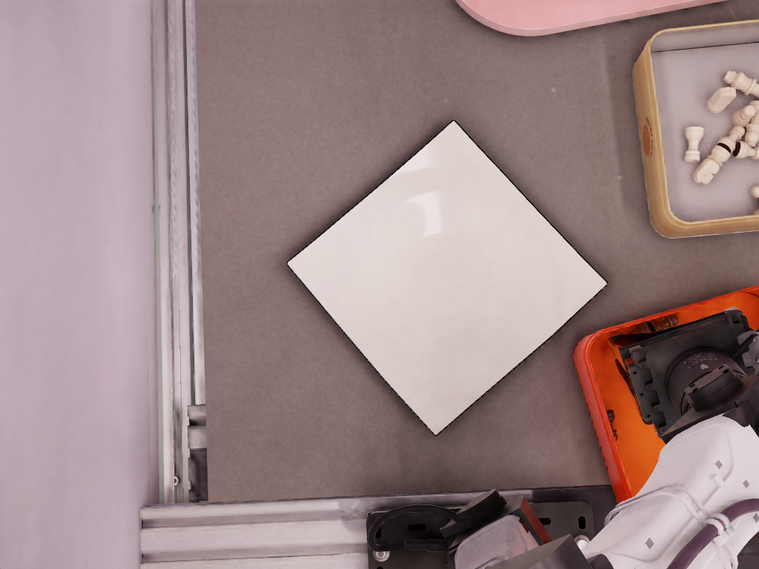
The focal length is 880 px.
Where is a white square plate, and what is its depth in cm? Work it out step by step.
Pixel: (509, 278)
Opposite edges: (373, 189), (522, 362)
Size in the image = √((522 − 373)² + (362 − 189)²) = 228 px
Real size ≈ 21.2 cm
Distance = focal length × real size / size in the image = 880 × 21.2 / 228 = 81.8 cm
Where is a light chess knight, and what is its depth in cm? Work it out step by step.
Pixel: (720, 154)
Opposite edges: (696, 182), (724, 148)
Size in the image = √((724 − 696)² + (182 − 148)²) = 44 px
Real size ≈ 3.9 cm
Distance = focal length × real size / size in the image = 880 × 3.9 / 44 = 78.0 cm
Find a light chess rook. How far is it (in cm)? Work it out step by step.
Pixel: (691, 153)
Opposite edges: (694, 126), (694, 162)
Size in the image = 162 − 126 = 36 px
Real size ≈ 3.3 cm
Distance = focal length × real size / size in the image = 880 × 3.3 / 36 = 80.7 cm
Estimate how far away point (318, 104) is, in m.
0.864
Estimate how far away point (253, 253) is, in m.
0.847
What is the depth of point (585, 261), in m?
0.807
